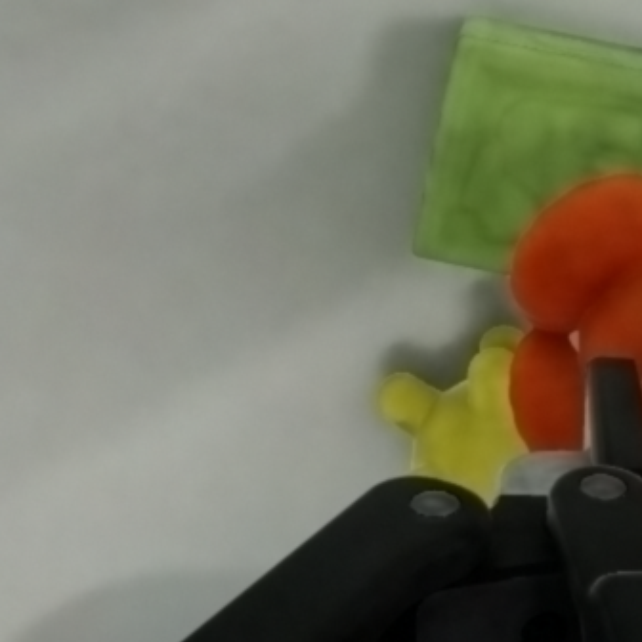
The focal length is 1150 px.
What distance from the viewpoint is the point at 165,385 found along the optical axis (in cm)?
35.3

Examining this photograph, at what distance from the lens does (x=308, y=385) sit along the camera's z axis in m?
0.346

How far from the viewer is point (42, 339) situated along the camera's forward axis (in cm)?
35.3

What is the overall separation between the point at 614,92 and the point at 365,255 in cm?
10.1

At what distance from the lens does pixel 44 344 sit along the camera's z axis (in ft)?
1.160

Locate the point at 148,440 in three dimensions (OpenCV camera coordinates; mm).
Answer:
(-51, 35, 360)

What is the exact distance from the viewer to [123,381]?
35.4cm

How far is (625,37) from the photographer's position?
295 mm

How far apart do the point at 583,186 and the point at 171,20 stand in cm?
15.9

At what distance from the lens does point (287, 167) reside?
0.323 metres

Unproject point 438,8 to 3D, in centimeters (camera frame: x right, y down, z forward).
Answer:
(3.1, -8.3, 30.0)

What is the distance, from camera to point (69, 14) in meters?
0.317

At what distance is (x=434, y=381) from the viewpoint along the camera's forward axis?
339mm

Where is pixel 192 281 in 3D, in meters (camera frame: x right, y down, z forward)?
(-0.036, -0.012, 0.339)
